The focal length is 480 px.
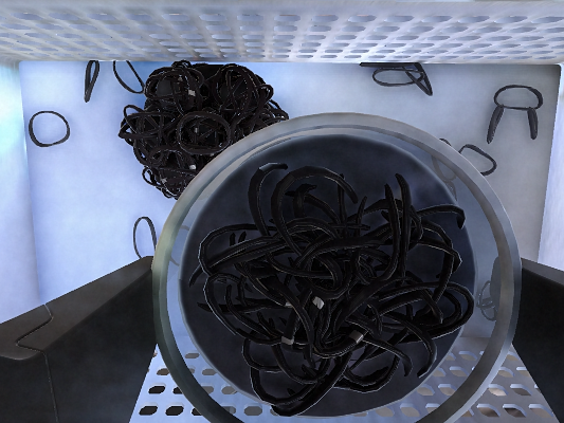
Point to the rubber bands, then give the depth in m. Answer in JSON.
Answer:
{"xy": [282, 246], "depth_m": 0.106}

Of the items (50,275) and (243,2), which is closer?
(243,2)

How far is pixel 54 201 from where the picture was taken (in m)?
0.239

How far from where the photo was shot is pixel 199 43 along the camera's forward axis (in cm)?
18.7

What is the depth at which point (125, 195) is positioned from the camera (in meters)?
0.240

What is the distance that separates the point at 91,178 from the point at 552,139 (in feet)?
0.748

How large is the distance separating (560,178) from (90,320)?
0.233 meters

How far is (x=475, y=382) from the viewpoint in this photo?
0.108 meters

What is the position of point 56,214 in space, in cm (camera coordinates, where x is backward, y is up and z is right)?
(-24.1, -0.1, -11.4)

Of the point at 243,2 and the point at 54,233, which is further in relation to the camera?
the point at 54,233

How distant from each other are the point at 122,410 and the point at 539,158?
229mm

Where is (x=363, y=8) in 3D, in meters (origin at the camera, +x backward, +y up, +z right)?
(-0.131, 0.055, 0.022)

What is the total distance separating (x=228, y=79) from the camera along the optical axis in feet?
0.670

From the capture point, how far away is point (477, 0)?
0.124m

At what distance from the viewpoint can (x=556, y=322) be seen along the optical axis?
0.305ft

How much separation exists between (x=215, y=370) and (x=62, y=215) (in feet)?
0.525

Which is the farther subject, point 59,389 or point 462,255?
point 462,255

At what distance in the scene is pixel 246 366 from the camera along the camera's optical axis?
0.372ft
